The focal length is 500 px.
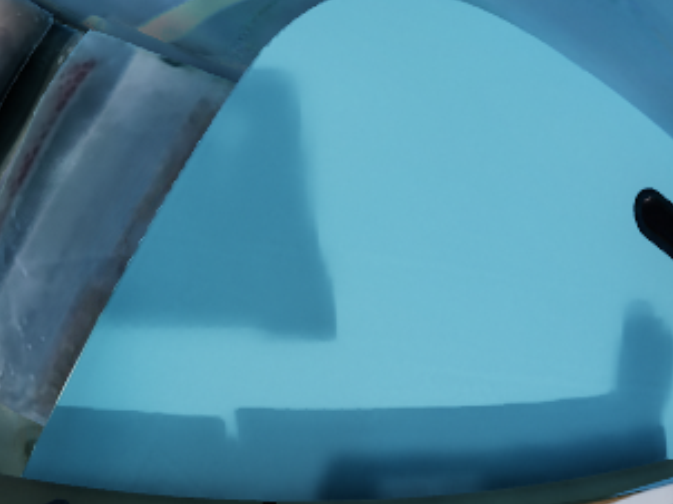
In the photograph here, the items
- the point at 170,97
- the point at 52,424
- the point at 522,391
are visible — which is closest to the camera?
the point at 52,424

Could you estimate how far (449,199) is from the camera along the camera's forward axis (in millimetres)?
167

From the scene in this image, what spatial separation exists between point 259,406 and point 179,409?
26 millimetres

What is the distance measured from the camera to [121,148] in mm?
295

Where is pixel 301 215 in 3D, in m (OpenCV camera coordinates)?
(-0.011, -0.012, 0.160)

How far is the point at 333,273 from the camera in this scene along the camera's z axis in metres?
0.159

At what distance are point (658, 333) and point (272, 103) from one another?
17.2 centimetres

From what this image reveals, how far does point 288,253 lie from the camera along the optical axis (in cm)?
15.8

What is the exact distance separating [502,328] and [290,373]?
0.239 feet

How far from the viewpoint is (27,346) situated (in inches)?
10.82

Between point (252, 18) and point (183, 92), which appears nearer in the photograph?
point (252, 18)

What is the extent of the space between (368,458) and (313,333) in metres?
0.045

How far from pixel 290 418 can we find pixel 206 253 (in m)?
0.059

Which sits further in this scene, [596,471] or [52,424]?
[596,471]

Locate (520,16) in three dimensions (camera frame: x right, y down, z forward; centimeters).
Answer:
(7.8, -9.6, 18.2)

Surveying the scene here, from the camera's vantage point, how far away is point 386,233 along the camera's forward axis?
0.535ft

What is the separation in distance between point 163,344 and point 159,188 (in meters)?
0.176

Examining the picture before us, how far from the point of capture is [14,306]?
272 millimetres

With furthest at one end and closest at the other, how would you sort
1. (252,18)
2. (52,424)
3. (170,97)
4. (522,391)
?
(170,97)
(252,18)
(522,391)
(52,424)

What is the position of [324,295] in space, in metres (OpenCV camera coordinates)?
(-0.004, 0.014, 0.158)

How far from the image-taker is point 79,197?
28.7 cm

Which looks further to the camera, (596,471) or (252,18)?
(252,18)

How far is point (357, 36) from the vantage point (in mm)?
171
